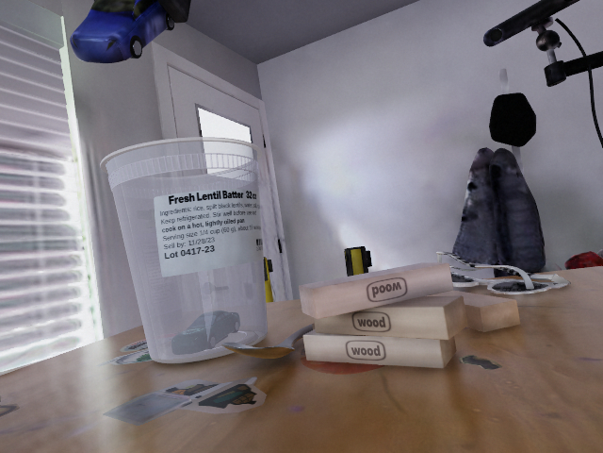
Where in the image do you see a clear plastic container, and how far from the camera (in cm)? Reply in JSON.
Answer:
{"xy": [200, 256], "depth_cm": 24.2}

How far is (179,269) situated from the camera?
0.790ft

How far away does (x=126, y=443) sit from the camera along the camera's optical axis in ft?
0.479

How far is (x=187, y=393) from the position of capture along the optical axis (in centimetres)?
19.1

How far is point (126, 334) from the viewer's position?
15.66 inches

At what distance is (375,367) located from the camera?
0.186 meters

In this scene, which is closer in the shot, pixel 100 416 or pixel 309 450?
pixel 309 450

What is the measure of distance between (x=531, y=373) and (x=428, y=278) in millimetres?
59

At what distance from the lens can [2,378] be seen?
0.284 m

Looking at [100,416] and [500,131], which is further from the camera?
[500,131]

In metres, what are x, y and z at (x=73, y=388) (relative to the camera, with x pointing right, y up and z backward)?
(-0.137, -0.097, -0.231)

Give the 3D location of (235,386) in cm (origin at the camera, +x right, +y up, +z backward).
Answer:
(-3.3, -7.9, -19.0)

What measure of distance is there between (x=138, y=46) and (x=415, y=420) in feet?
0.683

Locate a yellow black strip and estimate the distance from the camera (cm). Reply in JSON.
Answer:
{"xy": [357, 264], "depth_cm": 120.7}

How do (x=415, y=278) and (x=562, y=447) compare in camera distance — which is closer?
(x=562, y=447)

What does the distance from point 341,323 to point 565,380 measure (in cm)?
9.7

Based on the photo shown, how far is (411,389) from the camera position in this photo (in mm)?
155

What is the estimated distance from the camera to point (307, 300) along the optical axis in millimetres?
187

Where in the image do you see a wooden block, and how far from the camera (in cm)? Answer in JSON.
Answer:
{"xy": [390, 317], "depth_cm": 18.1}

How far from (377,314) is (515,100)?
6.301ft

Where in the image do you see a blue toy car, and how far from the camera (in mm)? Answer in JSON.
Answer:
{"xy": [139, 25], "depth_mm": 194}

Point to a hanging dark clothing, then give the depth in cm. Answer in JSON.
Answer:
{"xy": [513, 211], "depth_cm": 183.2}
